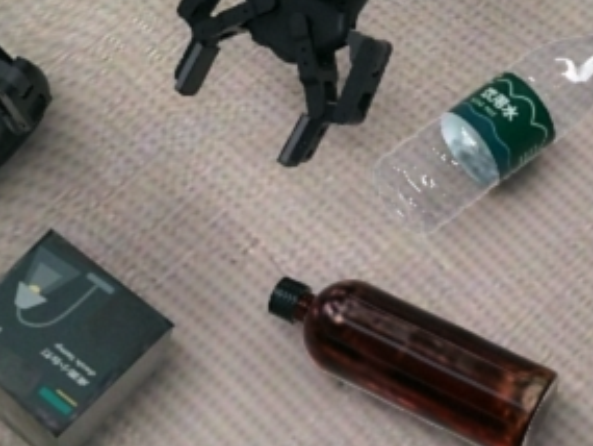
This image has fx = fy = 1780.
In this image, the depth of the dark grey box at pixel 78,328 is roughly 45.1 in.
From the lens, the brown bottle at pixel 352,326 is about 44.8 in away.
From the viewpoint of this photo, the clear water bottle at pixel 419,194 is 46.9 in away.
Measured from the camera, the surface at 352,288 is 45.4 in away.
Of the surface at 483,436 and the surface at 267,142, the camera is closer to the surface at 483,436.
